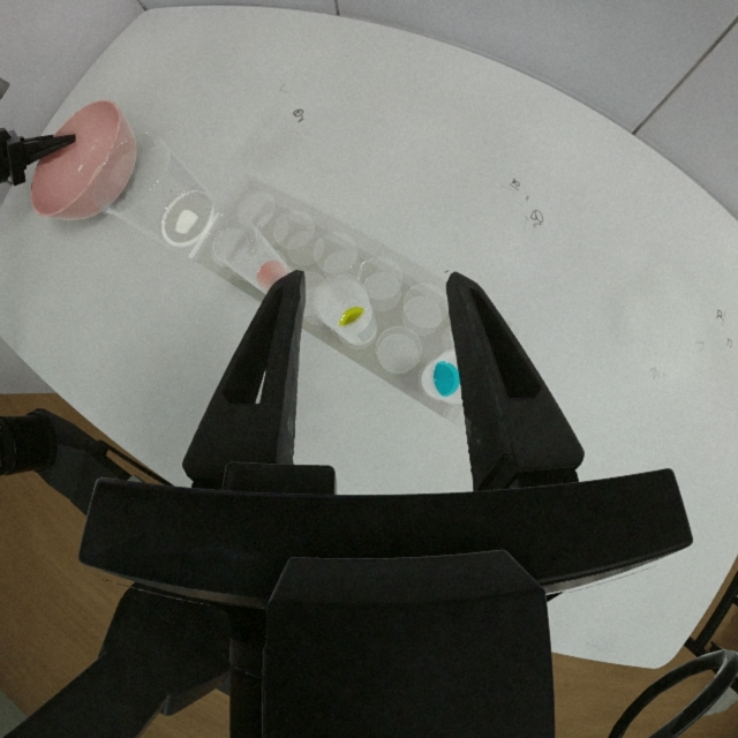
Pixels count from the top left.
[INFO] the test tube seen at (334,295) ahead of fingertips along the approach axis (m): 0.087
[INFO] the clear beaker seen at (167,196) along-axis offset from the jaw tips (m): 0.175
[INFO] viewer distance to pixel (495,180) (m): 0.323
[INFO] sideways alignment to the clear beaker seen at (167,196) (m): 0.162 left
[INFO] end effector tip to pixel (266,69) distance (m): 0.422
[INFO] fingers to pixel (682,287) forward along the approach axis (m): 0.160
